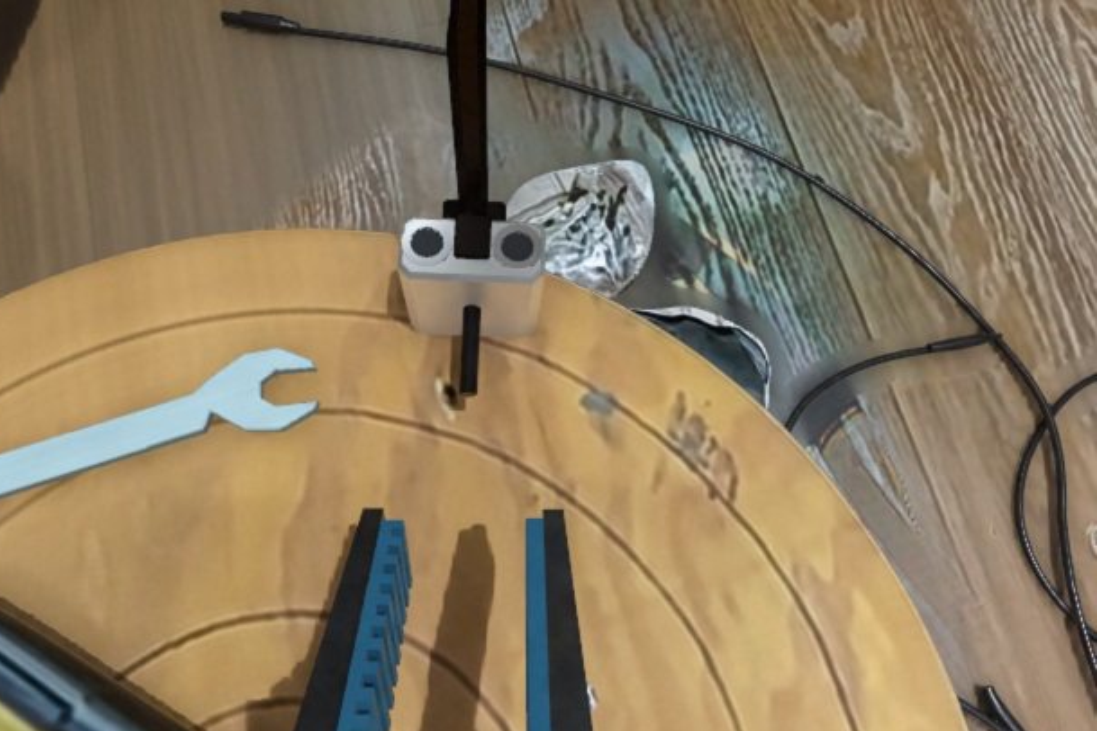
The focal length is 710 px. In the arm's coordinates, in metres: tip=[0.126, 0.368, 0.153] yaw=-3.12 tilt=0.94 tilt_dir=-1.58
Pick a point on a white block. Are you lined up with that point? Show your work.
White block: at (449, 270)
Where the gripper would land, going straight down: (471, 571)
Gap right in the image ~ -0.006 m
Gap up in the image ~ 0.069 m
Image right, in the arm's axes = (cos(yaw), sin(yaw)) = (cos(-3.12), sin(-3.12)) = (-1.000, -0.022)
Image up, in the arm's axes = (-sin(yaw), cos(yaw)) = (0.022, -1.000)
Move = gap right * image right + gap up * image up = -0.006 * (-1.000, -0.022) + 0.069 * (0.022, -1.000) = (0.008, -0.069) m
Target = tip + move = (0.126, 0.368) + (0.008, -0.069) = (0.134, 0.299) m
Length of the move = sqrt(0.008**2 + (-0.069)**2) = 0.069 m
Lined up (within 0.02 m)? 0.069 >= 0.02, so no
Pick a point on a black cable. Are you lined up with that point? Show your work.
Black cable: at (809, 397)
Where the gripper would land, going straight down: (471, 571)
Gap right in the image ~ 0.167 m
Gap up in the image ~ 0.100 m
Image right, in the arm's axes = (cos(yaw), sin(yaw)) = (cos(-3.12), sin(-3.12)) = (-1.000, -0.022)
Image up, in the arm's axes = (-sin(yaw), cos(yaw)) = (0.022, -1.000)
Move = gap right * image right + gap up * image up = 0.167 * (-1.000, -0.022) + 0.100 * (0.022, -1.000) = (-0.165, -0.104) m
Target = tip + move = (0.126, 0.368) + (-0.165, -0.104) = (-0.039, 0.264) m
Length of the move = sqrt((-0.165)**2 + (-0.104)**2) = 0.195 m
Lined up (within 0.02 m)? 0.195 >= 0.02, so no
